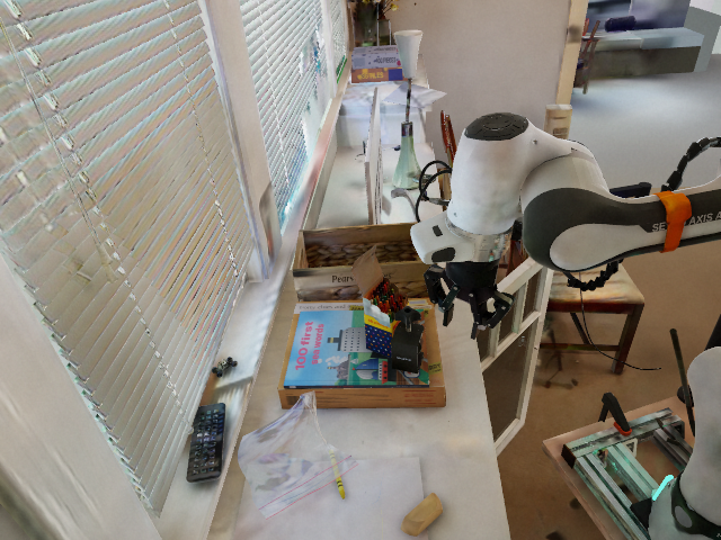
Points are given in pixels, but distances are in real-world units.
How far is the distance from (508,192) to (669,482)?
69.7 cm

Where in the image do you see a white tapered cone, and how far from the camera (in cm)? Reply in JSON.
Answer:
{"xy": [410, 37], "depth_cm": 175.2}

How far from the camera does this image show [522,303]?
147.7 cm

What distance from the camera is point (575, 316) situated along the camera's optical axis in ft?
8.04

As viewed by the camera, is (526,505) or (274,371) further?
(526,505)

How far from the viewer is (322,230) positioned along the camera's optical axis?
1.20 metres

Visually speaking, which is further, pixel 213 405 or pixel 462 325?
pixel 462 325

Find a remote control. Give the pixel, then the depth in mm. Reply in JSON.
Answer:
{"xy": [199, 462], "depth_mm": 729}

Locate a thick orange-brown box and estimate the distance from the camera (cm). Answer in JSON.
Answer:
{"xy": [321, 399], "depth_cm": 89.6}

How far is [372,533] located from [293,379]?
0.28m

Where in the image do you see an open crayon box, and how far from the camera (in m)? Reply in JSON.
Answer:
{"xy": [376, 322], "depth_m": 0.887}

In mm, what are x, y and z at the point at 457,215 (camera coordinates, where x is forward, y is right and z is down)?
(635, 123, -69)

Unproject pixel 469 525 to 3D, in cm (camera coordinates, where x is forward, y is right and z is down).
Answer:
(72.2, 15.6, 36.8)

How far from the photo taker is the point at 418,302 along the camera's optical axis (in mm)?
1061

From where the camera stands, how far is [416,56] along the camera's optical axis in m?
1.81

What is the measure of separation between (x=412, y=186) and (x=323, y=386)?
4.357 feet

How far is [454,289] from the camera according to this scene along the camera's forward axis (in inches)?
29.30

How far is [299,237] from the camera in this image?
1.17 m

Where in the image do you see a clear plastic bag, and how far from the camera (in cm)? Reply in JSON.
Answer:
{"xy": [293, 447], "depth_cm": 78.0}

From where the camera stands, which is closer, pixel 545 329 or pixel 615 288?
pixel 615 288

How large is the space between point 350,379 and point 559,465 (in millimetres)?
551

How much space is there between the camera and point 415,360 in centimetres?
86.1

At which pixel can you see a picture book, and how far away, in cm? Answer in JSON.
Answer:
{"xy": [321, 354], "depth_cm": 93.6}
